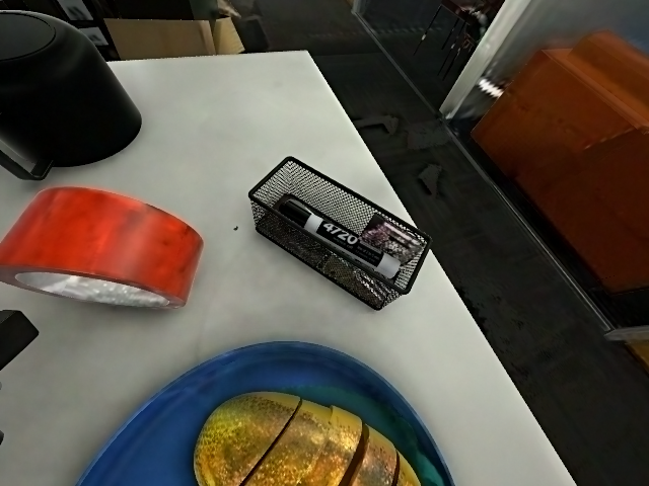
Depth-wise, of the black wire mesh holder located at [395, 220] and the red tape roll located at [71, 249], the nearer is the red tape roll.
The distance between the lens and the black mug located at [91, 116] is 9.1 inches.
Of the point at [226, 64] and the whiteboard marker located at [385, 261], the more remote from the camera is the point at [226, 64].
The segment joining the whiteboard marker located at [385, 261] and the point at [9, 115] has a length of 13.5 inches.
The depth of the point at [9, 115] is 7.8 inches.
The red tape roll located at [71, 249] and the black mug located at [91, 116] are 7.6 inches apart.
The point at [276, 373] appears at a camera distance of 7.4 inches.
